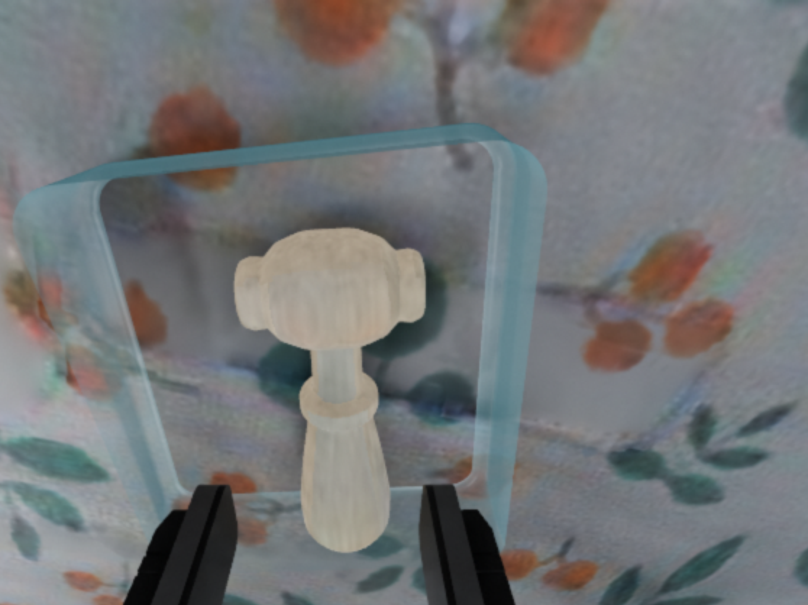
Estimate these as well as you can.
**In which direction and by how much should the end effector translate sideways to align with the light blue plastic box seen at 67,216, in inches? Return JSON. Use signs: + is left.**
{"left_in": 3}

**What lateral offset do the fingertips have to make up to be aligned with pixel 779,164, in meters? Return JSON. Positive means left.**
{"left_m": -0.12}

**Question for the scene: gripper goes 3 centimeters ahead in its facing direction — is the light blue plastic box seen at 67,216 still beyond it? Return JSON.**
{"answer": true}

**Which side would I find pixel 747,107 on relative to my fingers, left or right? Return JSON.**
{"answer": "right"}

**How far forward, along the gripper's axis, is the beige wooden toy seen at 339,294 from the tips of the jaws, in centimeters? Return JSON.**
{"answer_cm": 2}

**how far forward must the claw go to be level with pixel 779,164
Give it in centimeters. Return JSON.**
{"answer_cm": 5}

